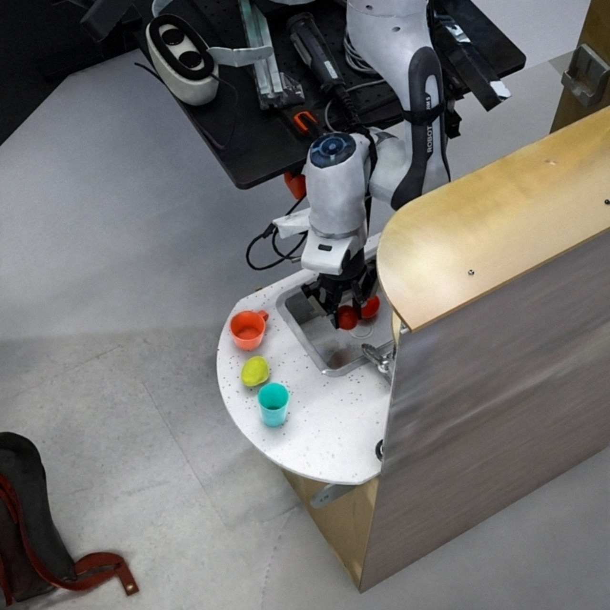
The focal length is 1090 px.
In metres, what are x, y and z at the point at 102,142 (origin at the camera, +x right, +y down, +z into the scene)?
(-0.514, -0.412, 2.783)

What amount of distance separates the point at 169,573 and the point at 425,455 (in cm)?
70.3

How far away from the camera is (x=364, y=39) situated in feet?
4.93

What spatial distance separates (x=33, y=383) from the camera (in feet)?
7.86

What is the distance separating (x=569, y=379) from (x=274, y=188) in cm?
110.3

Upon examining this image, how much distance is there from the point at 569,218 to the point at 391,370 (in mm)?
368

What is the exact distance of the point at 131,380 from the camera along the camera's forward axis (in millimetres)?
2406

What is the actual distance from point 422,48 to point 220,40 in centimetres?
60.0

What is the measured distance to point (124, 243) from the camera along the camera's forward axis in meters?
2.61

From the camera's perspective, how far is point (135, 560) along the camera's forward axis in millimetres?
2181

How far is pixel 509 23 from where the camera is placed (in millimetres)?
3056

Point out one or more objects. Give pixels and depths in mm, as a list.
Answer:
- black corded cylinder [324, 62]: 1887 mm
- headset [184, 53]: 1875 mm
- orange cup [245, 336]: 1806 mm
- red tomato [348, 322]: 1801 mm
- teal cup [278, 403]: 1728 mm
- grey cable [372, 71]: 1920 mm

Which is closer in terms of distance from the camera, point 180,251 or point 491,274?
point 491,274

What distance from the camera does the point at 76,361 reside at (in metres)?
2.43

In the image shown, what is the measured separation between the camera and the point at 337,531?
2098 mm

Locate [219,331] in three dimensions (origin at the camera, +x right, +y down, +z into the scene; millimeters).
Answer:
(-194, 61, 2480)

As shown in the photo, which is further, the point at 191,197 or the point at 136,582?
the point at 191,197

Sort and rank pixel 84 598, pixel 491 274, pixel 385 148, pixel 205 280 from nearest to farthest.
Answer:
1. pixel 491 274
2. pixel 385 148
3. pixel 84 598
4. pixel 205 280
